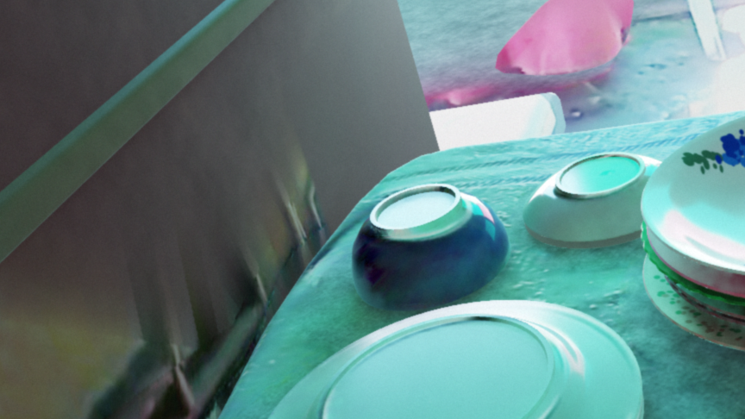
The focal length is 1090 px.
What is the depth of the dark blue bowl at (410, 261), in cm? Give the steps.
Actual size ≈ 12.2 cm
Opposite edges: (351, 271), (500, 221)
Size in pixels = √((500 − 351)² + (271 − 221)²) = 157 px
Distance from the camera = focal length × actual size / size in pixels = 1090 × 12.2 / 157 = 84.7 cm
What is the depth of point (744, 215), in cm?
72.7
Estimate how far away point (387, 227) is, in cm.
83.1
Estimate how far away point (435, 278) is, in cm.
81.3
